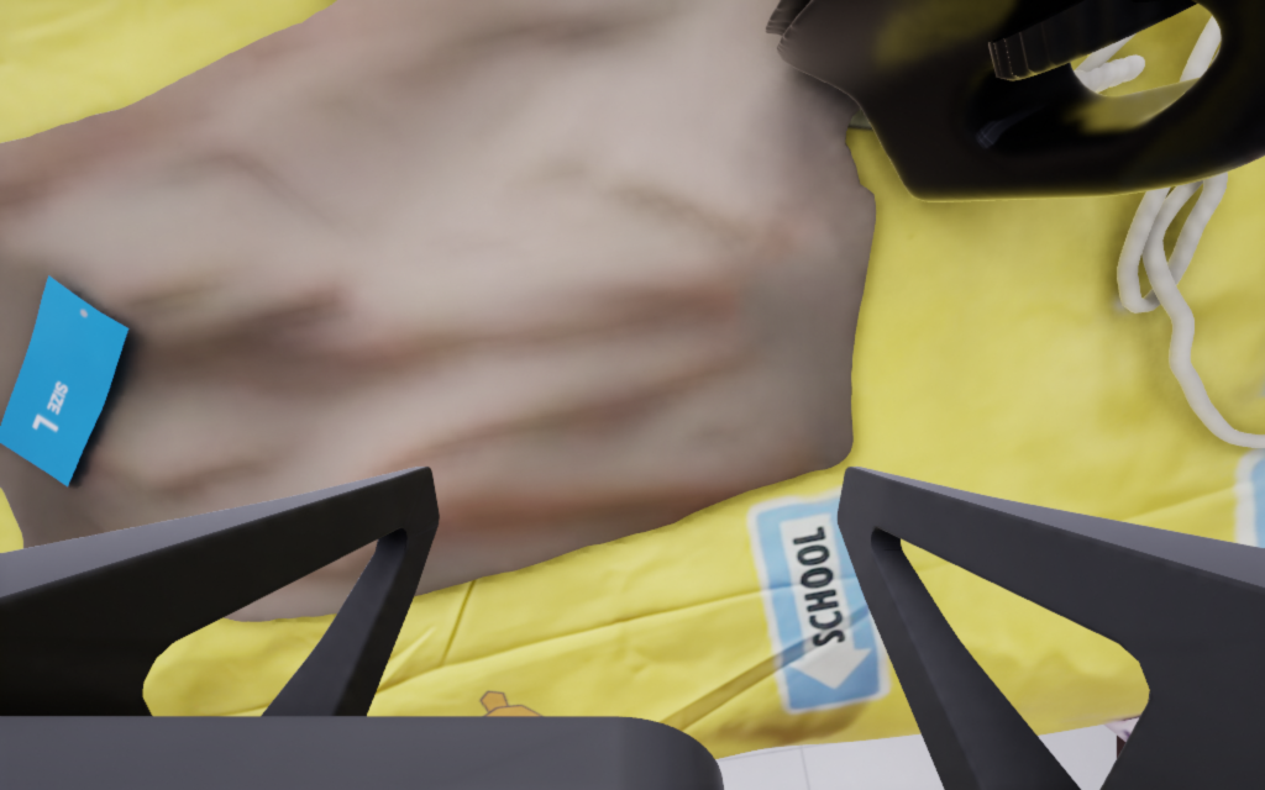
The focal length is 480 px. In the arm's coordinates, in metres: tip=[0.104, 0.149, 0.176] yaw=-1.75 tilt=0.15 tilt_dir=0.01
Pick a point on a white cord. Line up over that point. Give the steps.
White cord: at (1139, 245)
Going straight down, the gripper lands at: (642, 380)
Gap right in the picture ≈ 0.213 m
Gap up in the picture ≈ 0.063 m
Picture right, in the arm's axes = (cos(yaw), sin(yaw)) = (cos(-1.75), sin(-1.75)) = (-0.178, -0.984)
Picture up, in the arm's axes = (-sin(yaw), cos(yaw)) = (0.984, -0.178)
Move = gap right * picture right + gap up * picture up = 0.213 * (-0.178, -0.984) + 0.063 * (0.984, -0.178) = (0.024, -0.221) m
New position = tip + move = (0.104, 0.149) + (0.024, -0.221) = (0.128, -0.072) m
Distance to move = sqrt(0.024^2 + (-0.221)^2) = 0.222 m
Already lined up (within 0.02 m)? 0.222 >= 0.02, so no
